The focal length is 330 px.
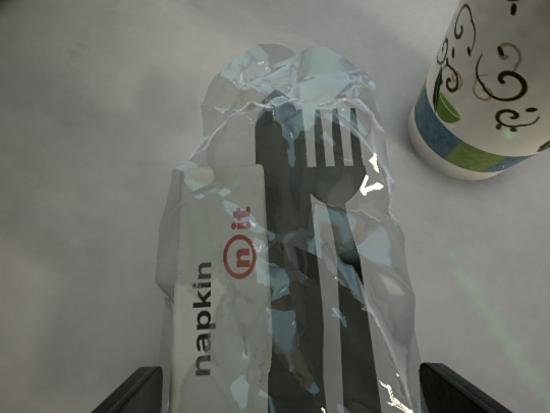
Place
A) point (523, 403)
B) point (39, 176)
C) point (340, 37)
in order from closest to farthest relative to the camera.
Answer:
point (523, 403) → point (39, 176) → point (340, 37)

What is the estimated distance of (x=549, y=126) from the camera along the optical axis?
119 mm

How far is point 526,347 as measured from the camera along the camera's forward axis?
14.6cm

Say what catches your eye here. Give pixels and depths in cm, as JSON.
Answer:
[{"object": "black cutlery", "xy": [256, 193], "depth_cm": 9.7}]

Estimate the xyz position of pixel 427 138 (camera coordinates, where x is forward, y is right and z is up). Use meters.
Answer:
(0.164, 0.075, 0.034)

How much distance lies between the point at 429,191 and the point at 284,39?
12.6cm

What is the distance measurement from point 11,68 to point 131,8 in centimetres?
8.0

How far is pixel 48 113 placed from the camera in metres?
0.182

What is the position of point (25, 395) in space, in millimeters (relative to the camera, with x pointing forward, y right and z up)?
(134, -100, -75)

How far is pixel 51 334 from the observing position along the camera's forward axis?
5.60 inches

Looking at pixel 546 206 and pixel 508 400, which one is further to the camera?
pixel 546 206

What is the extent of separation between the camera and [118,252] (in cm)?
15.6

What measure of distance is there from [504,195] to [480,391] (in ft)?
0.432

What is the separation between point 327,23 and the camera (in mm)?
212

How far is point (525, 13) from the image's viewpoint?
0.308 feet

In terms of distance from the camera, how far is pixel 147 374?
82 millimetres

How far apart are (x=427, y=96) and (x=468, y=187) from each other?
0.175 feet

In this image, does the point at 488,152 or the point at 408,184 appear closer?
the point at 488,152
